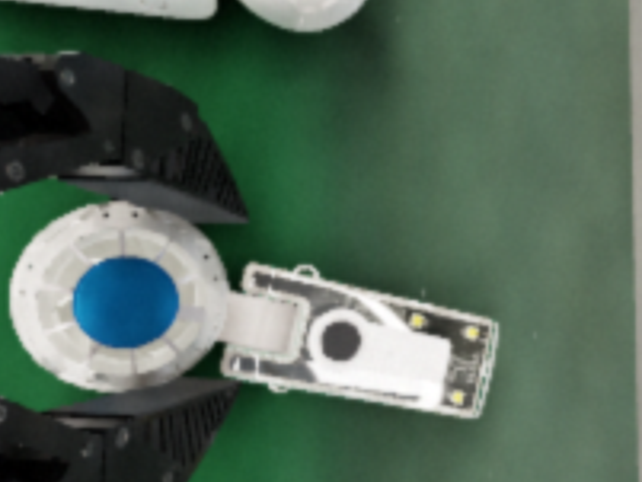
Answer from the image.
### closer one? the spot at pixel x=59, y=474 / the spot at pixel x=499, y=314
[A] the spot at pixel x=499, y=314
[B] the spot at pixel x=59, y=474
B

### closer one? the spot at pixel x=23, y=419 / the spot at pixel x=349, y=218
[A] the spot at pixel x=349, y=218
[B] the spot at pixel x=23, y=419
B

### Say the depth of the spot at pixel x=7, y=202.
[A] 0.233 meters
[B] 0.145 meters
A

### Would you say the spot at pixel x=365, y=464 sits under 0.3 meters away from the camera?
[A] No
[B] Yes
B

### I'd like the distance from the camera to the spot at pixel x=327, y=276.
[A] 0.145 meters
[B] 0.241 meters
B

